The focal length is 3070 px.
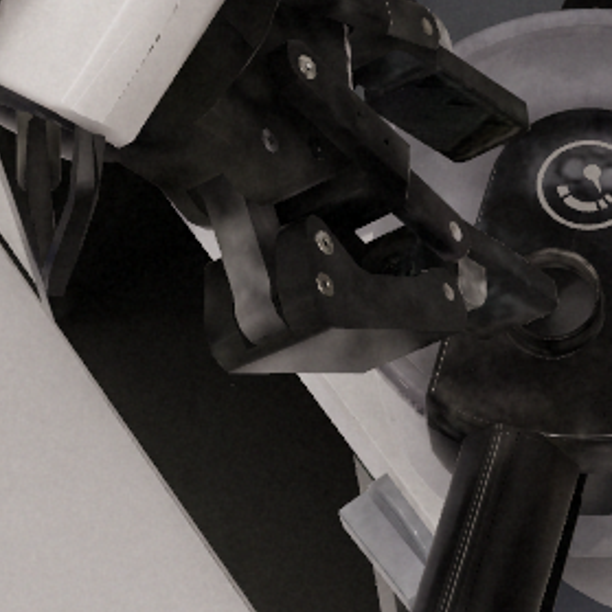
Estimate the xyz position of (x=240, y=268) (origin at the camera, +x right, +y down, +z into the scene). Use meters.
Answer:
(-0.013, -0.007, 0.606)

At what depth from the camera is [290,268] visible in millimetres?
600

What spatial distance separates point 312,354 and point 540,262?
142 mm

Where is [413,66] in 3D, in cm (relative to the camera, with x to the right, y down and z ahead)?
(2.4, -5.3, 68.4)

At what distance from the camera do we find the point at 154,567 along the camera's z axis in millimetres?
1408

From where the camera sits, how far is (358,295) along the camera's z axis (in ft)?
2.00

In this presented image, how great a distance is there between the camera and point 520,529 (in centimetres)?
72.5

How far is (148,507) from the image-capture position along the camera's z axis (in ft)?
4.67

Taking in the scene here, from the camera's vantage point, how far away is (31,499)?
1430mm

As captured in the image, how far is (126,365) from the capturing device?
1.37 meters

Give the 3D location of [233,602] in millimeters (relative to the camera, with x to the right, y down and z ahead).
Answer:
(-33, 134, 1396)

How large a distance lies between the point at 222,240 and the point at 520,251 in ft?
0.52

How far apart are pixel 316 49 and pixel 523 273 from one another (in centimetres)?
7.5

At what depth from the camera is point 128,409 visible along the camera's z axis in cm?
135.6

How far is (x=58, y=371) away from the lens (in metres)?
1.46
